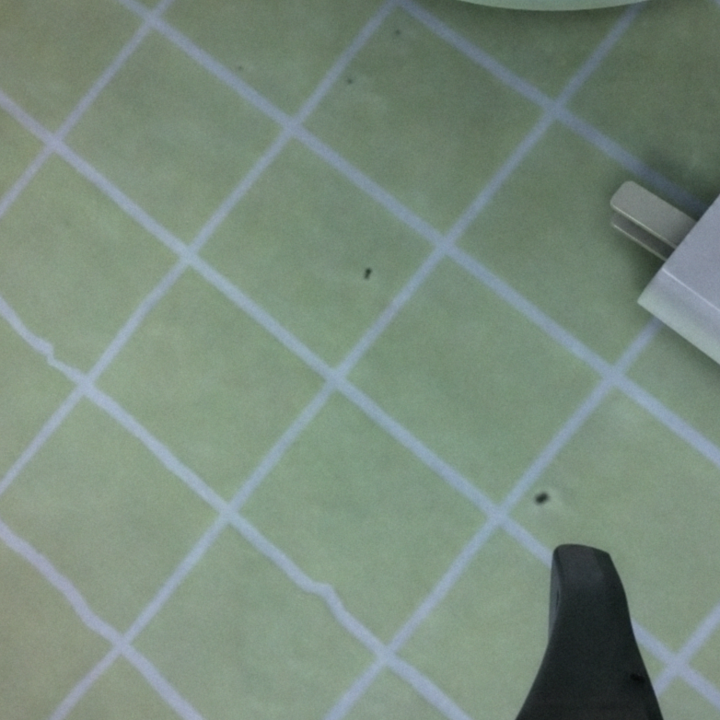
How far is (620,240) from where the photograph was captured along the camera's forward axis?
7.74 inches

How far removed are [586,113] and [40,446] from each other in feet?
0.49

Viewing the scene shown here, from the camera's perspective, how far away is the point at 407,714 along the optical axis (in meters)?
0.20

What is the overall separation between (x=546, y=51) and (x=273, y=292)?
84mm

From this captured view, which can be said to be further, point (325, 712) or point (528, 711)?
point (325, 712)

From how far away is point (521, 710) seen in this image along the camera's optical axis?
7.8cm

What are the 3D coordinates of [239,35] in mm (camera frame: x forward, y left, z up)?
(221, 29, 79)

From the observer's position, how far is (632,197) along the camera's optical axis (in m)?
0.18

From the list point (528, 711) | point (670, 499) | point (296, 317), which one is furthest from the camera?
point (296, 317)

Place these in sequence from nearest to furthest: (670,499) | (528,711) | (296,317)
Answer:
1. (528,711)
2. (670,499)
3. (296,317)

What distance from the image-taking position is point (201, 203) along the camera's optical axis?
218 millimetres

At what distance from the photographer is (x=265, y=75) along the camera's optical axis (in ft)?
0.72

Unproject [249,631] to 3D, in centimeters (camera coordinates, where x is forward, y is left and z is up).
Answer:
(20.5, 2.5, -6.1)

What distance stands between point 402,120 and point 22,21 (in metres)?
0.10

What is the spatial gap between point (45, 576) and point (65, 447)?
31 millimetres

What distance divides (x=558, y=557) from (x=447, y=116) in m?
0.13

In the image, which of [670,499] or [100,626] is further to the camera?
[100,626]

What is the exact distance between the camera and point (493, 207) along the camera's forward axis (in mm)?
203

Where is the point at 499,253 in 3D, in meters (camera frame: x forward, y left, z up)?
(0.201, -0.031, 0.024)

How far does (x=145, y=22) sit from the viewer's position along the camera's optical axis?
0.743 ft

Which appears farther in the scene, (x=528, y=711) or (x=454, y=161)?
(x=454, y=161)

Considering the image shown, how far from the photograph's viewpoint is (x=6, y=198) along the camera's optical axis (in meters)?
0.23

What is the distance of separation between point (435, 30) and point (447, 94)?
0.63 inches
